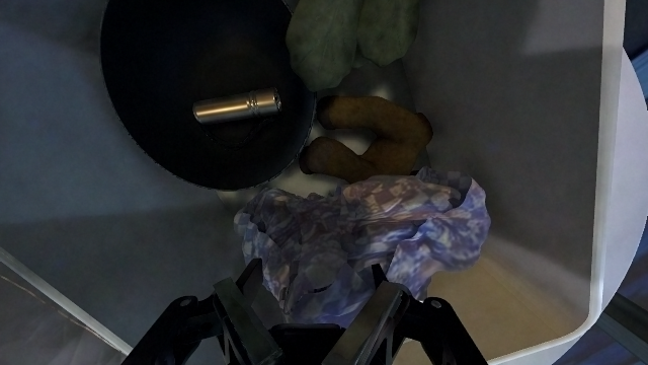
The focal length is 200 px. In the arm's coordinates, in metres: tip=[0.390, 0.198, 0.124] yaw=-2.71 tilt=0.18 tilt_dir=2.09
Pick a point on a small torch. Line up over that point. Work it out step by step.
Small torch: at (216, 108)
Going straight down, the gripper lands at: (317, 223)
Offset right in the picture ≈ -0.103 m
Offset up in the picture ≈ 0.123 m
Picture right, in the arm's axes = (cos(yaw), sin(yaw)) = (cos(-2.71), sin(-2.71)) = (-0.908, -0.418)
Picture up, in the arm's axes = (-sin(yaw), cos(yaw)) = (0.418, -0.908)
Move = offset right × picture right + offset up × picture up = -0.103 × (-0.908, -0.418) + 0.123 × (0.418, -0.908) = (0.145, -0.069) m
Goal = tip + move = (0.390, 0.198) + (0.145, -0.069) = (0.535, 0.129) m
Length of the move = √(0.145² + (-0.069)²) = 0.161 m
Lined up already (within 0.02 m)? 0.161 ≥ 0.02, so no
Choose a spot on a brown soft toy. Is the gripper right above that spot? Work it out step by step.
Brown soft toy: at (400, 126)
Going straight down, the gripper lands at: (317, 223)
Offset right in the picture ≈ 0.080 m
Offset up in the picture ≈ 0.109 m
Picture right, in the arm's axes = (cos(yaw), sin(yaw)) = (cos(-2.71), sin(-2.71)) = (-0.908, -0.418)
Picture up, in the arm's axes = (-sin(yaw), cos(yaw)) = (0.418, -0.908)
Move = offset right × picture right + offset up × picture up = 0.080 × (-0.908, -0.418) + 0.109 × (0.418, -0.908) = (-0.027, -0.132) m
Goal = tip + move = (0.390, 0.198) + (-0.027, -0.132) = (0.363, 0.066) m
Length of the move = √((-0.027)² + (-0.132)²) = 0.135 m
Lined up (within 0.02 m)? 0.135 ≥ 0.02, so no
